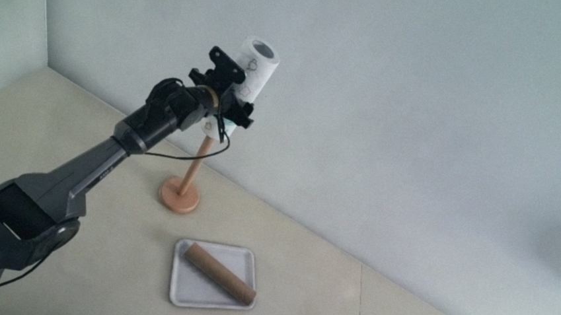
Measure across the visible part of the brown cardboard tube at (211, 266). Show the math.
Real span ≈ 24.3 cm
Endpoints: (189, 248), (252, 300)
Span in pixels = √((252 - 189)² + (300 - 248)²) = 82 px
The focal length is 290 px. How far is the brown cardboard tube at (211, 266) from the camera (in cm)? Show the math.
Depth = focal length × real span / span in pixels = 290 × 24.3 / 82 = 85.9 cm
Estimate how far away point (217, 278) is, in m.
0.863
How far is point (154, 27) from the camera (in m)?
0.809
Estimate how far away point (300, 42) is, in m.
0.737
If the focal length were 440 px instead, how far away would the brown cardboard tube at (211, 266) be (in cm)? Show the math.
Depth = focal length × real span / span in pixels = 440 × 24.3 / 82 = 130.4 cm
